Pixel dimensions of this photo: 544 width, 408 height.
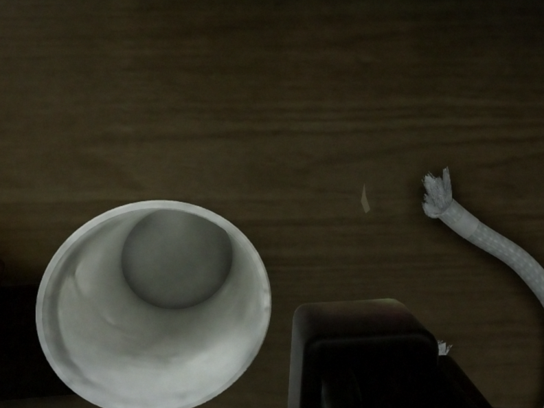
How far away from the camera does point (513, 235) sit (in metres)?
0.352

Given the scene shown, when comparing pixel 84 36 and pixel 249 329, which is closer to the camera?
pixel 249 329

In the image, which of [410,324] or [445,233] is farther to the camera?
[445,233]

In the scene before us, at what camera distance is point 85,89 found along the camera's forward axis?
338 mm

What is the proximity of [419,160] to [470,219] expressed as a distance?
44 millimetres

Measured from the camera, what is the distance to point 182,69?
0.337 metres

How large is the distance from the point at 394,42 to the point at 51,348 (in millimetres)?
233

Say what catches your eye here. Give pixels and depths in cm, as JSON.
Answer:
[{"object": "cup", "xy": [194, 320], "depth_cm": 32.2}]

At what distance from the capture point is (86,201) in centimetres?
34.5

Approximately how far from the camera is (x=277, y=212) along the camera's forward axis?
34.8 centimetres

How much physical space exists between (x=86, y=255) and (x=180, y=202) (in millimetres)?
63

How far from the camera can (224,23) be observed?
1.099 ft

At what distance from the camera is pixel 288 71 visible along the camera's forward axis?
33.9 cm

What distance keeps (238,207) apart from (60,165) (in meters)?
0.099

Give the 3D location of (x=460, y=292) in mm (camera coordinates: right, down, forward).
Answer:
(112, 53, 356)

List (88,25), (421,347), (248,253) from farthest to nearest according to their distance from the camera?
(88,25) → (248,253) → (421,347)

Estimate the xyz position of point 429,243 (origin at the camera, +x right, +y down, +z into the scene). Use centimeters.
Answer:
(9.2, 2.3, 35.2)

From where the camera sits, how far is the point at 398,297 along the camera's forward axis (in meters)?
0.355
